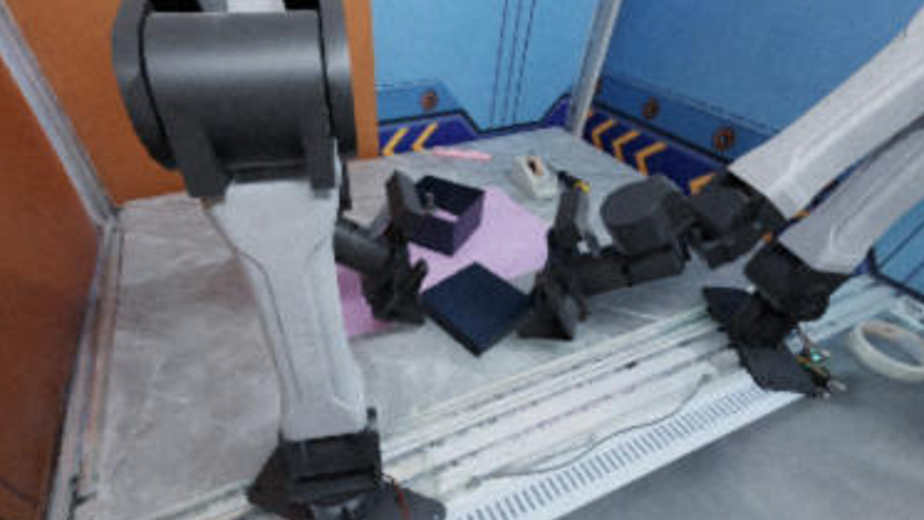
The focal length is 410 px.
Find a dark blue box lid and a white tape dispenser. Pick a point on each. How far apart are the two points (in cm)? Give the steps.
Dark blue box lid: pixel (479, 325), depth: about 56.3 cm
White tape dispenser: pixel (533, 167), depth: about 87.1 cm
Gap in the image plane: about 37.1 cm
Depth gap = 87.1 - 56.3 = 30.8 cm
Distance = sqrt(gap in the image plane^2 + depth gap^2) = sqrt(37.1^2 + 30.8^2) = 48.2 cm
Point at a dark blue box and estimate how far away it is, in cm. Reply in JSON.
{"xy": [469, 216], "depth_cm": 71.4}
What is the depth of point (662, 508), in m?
0.425
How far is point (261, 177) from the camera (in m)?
0.204
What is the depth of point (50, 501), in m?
0.465
